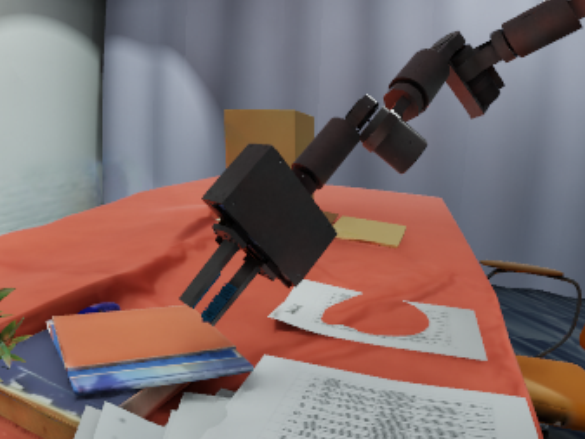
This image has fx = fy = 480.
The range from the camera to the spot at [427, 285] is 0.951 metres.
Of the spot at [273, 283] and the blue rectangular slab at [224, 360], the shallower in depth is the blue rectangular slab at [224, 360].
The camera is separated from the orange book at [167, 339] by 0.512 metres.
